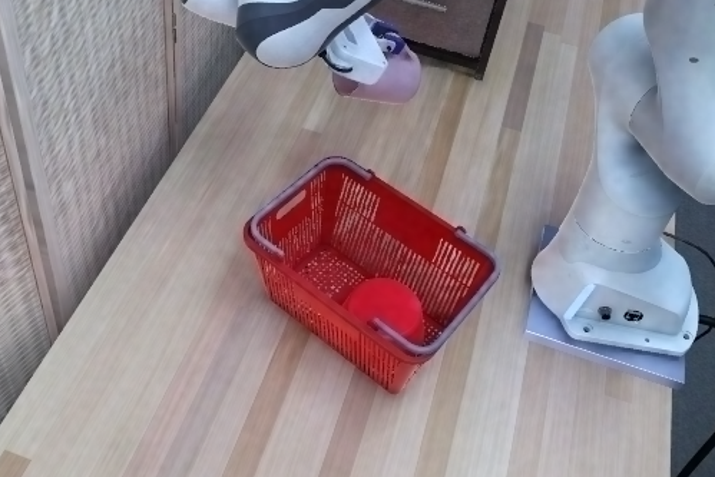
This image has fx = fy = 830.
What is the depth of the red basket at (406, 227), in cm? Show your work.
Physical size ~ 27.7 cm
Edges: (278, 194), (454, 332)
Apparent size = sqrt((454 - 278)**2 + (332 - 194)**2) = 224 px
Depth = focal length * physical size / apparent size = 830 * 27.7 / 224 = 102.6 cm
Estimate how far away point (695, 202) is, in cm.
242.4
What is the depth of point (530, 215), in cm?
127.3
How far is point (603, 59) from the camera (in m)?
0.946
